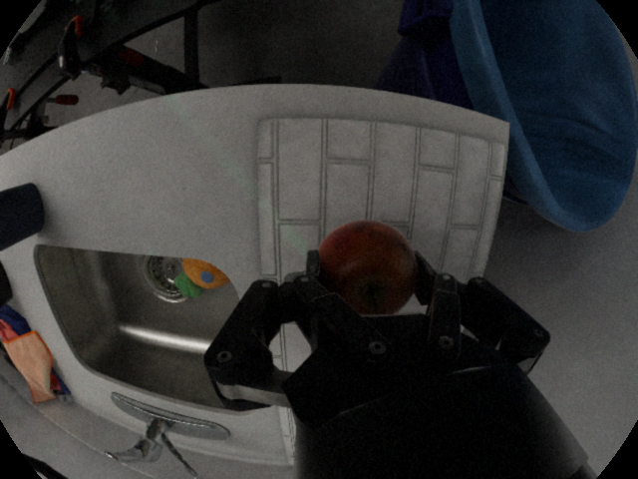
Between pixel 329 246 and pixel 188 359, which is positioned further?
pixel 188 359

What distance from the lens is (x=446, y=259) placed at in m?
0.21

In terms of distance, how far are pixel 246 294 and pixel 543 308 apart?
25.00 inches

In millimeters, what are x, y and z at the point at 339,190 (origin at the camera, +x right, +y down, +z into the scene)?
(16, -38, 193)

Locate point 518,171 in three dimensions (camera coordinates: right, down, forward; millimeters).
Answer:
(253, -86, 241)

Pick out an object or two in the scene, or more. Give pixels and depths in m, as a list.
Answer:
- faucet (152, 452): 0.230 m
- silver tap spout (157, 429): 0.276 m

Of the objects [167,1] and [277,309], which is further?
[167,1]

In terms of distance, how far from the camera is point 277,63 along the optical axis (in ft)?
2.87

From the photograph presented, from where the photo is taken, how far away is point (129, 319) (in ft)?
1.40

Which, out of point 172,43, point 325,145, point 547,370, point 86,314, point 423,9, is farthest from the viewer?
point 172,43

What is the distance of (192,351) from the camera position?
42.6 centimetres

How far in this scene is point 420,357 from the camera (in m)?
0.08

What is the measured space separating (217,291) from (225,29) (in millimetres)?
1130

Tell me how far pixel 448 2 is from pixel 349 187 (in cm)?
28.2

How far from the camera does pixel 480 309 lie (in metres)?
0.12

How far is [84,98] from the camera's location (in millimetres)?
825

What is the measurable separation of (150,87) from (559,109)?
96.1 centimetres

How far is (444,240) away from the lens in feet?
0.69
